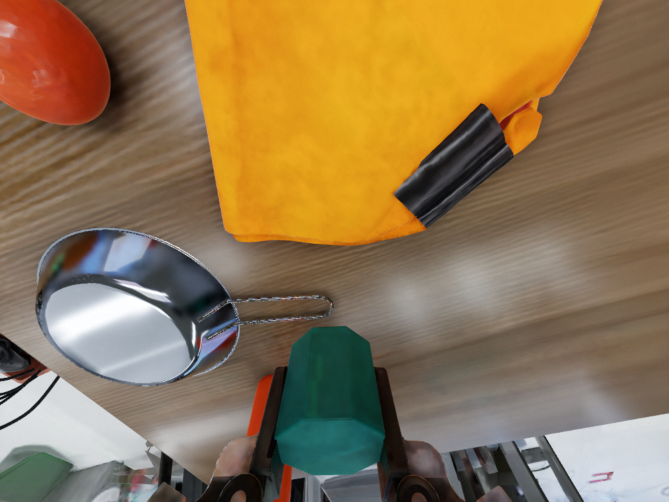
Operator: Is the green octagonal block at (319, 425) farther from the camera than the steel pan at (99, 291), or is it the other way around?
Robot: The steel pan.
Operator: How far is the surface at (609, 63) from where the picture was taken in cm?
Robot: 10.7 cm.
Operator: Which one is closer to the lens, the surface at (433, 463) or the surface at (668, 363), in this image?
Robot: The surface at (433, 463).
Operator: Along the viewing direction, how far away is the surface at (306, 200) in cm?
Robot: 11.5 cm.
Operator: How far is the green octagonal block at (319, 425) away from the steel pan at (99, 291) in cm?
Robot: 14.5 cm.
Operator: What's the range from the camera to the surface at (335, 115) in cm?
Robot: 9.9 cm.
